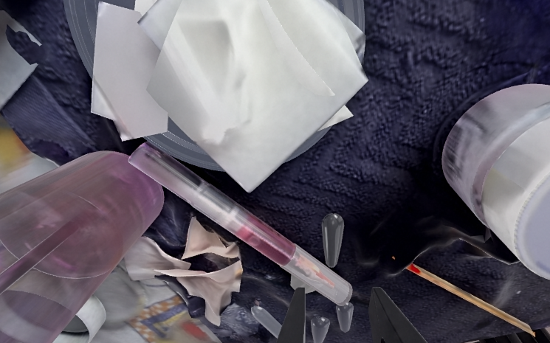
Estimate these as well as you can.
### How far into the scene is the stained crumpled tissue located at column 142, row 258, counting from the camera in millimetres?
~135 millimeters

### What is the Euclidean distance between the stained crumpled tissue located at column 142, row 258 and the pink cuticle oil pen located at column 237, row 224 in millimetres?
~56 millimeters

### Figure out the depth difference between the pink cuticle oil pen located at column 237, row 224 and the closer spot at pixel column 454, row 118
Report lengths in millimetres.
~26 millimeters

